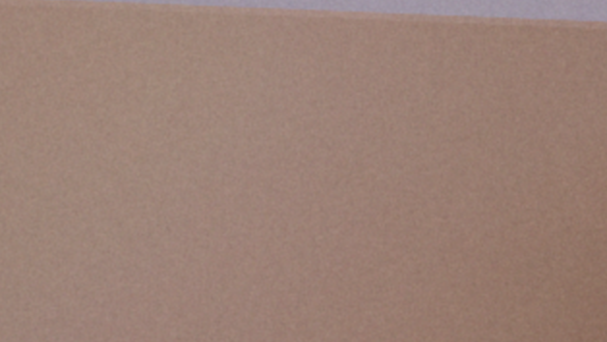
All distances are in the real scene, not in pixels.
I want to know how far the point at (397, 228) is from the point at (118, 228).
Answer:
2 cm.
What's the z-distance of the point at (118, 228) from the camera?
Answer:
8 cm.
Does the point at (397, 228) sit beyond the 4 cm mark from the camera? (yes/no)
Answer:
Yes.
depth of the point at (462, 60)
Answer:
8 cm.
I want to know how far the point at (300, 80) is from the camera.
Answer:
8 cm.
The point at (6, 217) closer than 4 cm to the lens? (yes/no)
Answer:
No.
